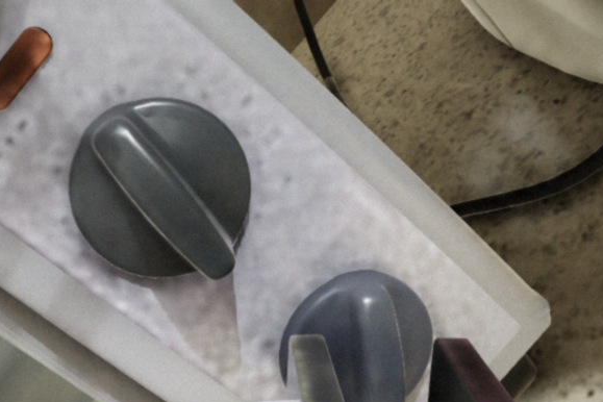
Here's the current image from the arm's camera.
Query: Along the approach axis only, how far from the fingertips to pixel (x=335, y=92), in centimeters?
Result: 26.7 centimeters along the approach axis.
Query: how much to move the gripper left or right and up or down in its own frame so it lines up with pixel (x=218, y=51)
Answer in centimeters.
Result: It's 3.5 centimeters to the left and 7.0 centimeters up.
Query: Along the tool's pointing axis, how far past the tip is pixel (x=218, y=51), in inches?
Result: 0.2 inches or so.
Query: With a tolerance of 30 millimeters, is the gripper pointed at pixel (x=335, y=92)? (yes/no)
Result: no
